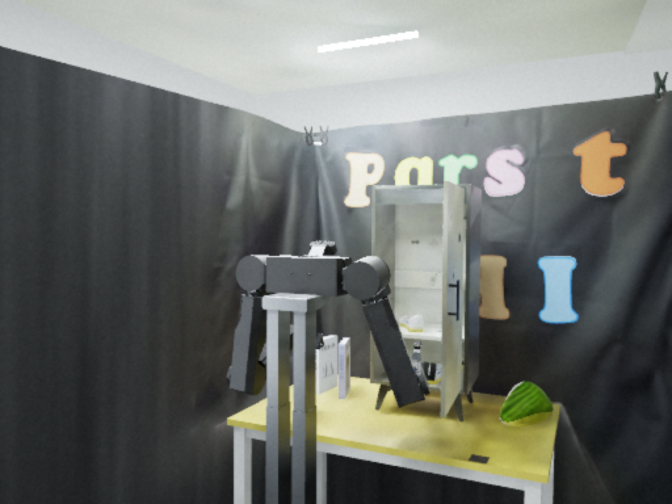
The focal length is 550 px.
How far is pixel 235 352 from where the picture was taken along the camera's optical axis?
6.134 ft

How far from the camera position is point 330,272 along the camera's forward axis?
1703 mm

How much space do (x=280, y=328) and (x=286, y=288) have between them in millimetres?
142

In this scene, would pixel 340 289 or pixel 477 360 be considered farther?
pixel 477 360

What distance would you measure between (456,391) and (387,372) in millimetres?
494

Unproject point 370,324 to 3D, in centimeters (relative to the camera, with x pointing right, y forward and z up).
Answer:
(10.6, 168.7, -22.2)

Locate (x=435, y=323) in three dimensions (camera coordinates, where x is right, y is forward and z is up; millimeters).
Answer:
(450, 2506, -325)

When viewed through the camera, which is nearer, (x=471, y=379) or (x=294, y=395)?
(x=294, y=395)

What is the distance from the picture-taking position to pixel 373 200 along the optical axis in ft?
7.48

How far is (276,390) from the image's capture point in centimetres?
169.8

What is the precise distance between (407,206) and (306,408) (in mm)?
1183

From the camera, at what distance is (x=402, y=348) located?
1.67 m

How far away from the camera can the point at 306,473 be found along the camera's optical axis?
166.7cm

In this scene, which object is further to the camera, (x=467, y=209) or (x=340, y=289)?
(x=467, y=209)

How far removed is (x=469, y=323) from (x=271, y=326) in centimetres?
85.6

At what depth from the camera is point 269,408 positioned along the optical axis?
5.600 feet

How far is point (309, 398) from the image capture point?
1.68 metres
